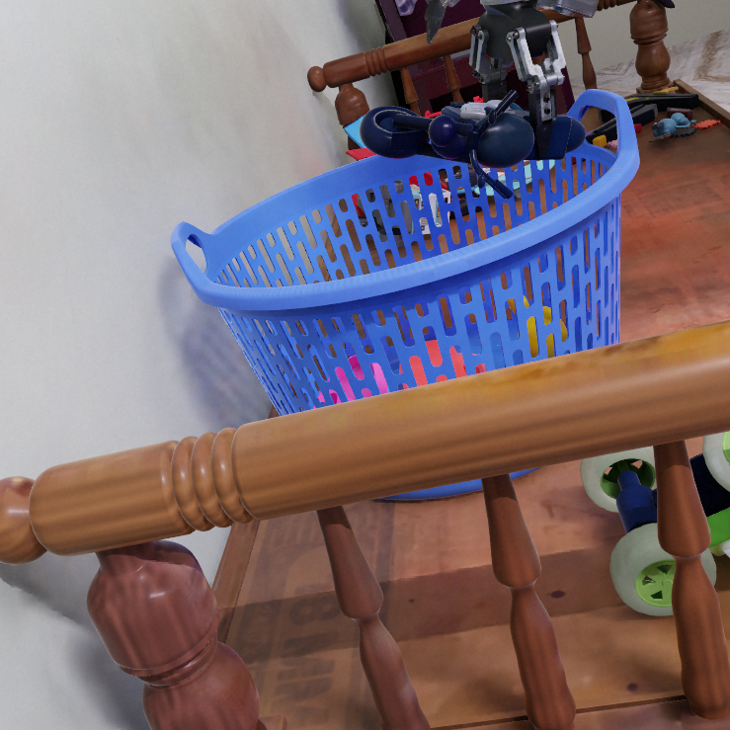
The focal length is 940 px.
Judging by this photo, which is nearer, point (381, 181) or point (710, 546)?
point (710, 546)

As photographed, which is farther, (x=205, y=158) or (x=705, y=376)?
(x=205, y=158)

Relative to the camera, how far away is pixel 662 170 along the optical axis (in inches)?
66.63

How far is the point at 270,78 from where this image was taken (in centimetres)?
186.7

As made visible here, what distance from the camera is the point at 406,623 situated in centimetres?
79.1

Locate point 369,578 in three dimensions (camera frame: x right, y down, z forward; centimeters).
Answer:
(0.3, 13.7, 60.3)

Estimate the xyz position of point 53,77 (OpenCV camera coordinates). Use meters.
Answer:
(-0.307, -0.283, 0.911)

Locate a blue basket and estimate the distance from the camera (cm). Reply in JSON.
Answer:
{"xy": [591, 205], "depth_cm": 81.5}

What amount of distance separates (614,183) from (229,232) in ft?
1.507

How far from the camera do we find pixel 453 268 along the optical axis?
775 millimetres

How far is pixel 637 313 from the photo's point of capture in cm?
120.3

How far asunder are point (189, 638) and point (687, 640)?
318 millimetres

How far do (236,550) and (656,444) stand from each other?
0.540 meters

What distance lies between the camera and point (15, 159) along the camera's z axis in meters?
0.793

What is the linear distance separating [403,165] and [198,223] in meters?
0.274

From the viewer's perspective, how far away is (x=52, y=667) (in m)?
0.648

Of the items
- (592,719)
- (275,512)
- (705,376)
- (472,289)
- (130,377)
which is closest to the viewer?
(705,376)

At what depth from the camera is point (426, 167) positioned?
1199 millimetres
